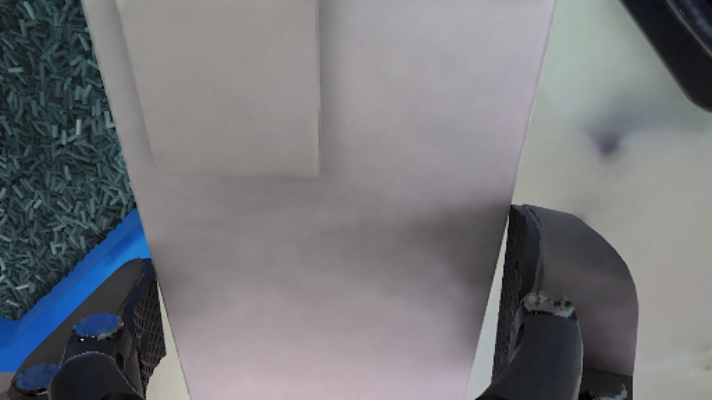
[request] So how much further back is the point at x=363, y=302 than the point at x=338, y=75, then? A rough figure will do.
[reply] approximately 0.04 meters
[request] How much more remote from the camera is the point at x=636, y=18 than the point at x=219, y=268? A rough figure will do.
[reply] approximately 0.09 meters
[request] How far away from the viewer does the point at x=159, y=153 sit? A rough figure will do.
[reply] approximately 0.11 meters
[request] From the viewpoint of this shot, is the point at x=434, y=271 under 0.2 meters away? (yes/no)
[reply] yes
[request] Give me the range from the camera to the point at x=225, y=324. A rough figure will do.
[reply] approximately 0.15 meters
